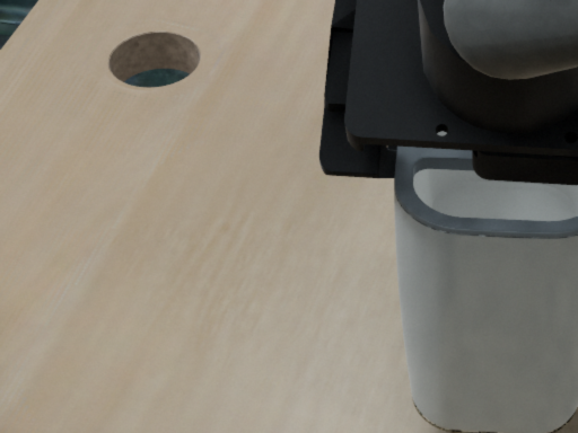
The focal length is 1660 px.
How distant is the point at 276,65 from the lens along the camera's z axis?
34.27 inches

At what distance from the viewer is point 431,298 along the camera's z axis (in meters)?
0.588

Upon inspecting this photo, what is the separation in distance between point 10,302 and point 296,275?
0.130 meters

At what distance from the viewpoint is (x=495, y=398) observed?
61.9 centimetres

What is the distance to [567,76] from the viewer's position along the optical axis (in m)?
0.485

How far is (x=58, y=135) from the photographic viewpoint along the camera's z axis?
83.5 centimetres

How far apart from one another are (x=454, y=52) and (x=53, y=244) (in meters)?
0.342

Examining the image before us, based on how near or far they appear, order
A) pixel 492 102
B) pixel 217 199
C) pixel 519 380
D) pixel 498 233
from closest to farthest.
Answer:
pixel 492 102, pixel 498 233, pixel 519 380, pixel 217 199

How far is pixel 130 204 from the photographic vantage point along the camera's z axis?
79.4 centimetres

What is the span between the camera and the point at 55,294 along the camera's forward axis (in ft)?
2.462

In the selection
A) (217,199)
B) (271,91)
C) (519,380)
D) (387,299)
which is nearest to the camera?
(519,380)

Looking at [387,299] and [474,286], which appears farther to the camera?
[387,299]

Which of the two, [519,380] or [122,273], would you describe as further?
[122,273]

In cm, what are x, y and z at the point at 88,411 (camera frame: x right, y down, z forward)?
(-8.4, 8.2, 69.8)

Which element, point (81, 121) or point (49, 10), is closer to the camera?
point (81, 121)

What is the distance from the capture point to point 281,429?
685mm

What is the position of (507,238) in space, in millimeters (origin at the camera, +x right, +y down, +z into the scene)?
(74, 7, 558)

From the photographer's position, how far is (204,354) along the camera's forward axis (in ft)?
2.358

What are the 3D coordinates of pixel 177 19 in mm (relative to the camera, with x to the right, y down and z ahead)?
(-61, -108, 906)

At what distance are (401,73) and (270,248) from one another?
0.251 metres

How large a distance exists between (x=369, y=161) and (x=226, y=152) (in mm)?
277

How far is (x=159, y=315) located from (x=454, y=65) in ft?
0.943

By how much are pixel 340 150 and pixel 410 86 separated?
1.53 inches
